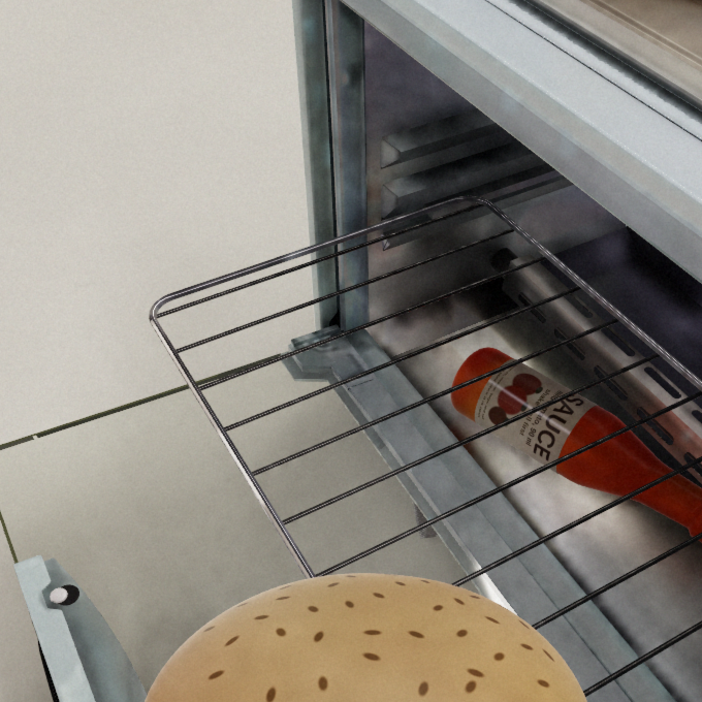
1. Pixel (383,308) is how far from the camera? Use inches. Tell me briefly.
Roughly 15 inches.
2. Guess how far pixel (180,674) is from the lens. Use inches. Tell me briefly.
It's roughly 5 inches from the lens.
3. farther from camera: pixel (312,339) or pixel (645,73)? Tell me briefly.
Looks like pixel (312,339).
